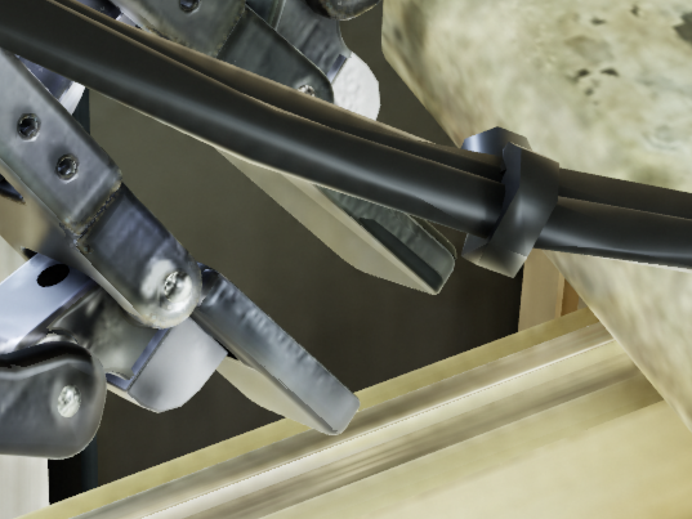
The photo places the spot at [223, 340] at a depth of 524 mm.
The spot at [170, 137] is more remote from the camera than the spot at [325, 48] by 273 mm.
From the viewpoint of this photo, the spot at [401, 425] is 754 mm away.
The depth of the spot at [440, 259] is 544 mm.
Along the camera's viewing axis, the spot at [99, 359] is 512 mm out.
The spot at [629, 343] has a depth from the camera of 724 mm.
